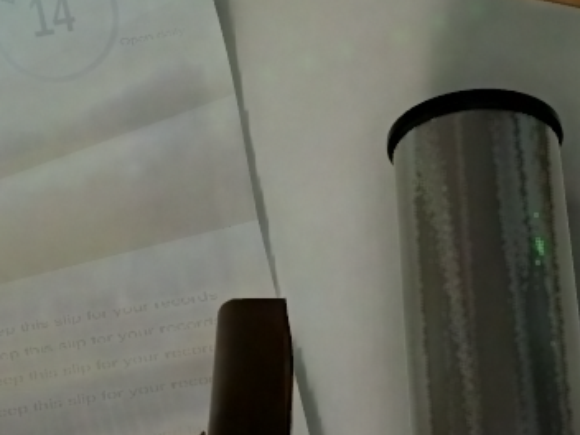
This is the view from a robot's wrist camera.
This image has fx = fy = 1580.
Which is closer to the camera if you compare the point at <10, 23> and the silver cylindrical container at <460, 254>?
the silver cylindrical container at <460, 254>
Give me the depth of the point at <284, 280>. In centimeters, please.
Its depth is about 32.1 centimeters.
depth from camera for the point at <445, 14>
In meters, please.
Somewhere near 0.346 meters.
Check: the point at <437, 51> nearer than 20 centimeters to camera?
no
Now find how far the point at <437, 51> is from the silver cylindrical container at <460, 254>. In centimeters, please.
Looks like 7.4 centimeters.
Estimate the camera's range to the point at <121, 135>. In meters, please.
0.341 meters.
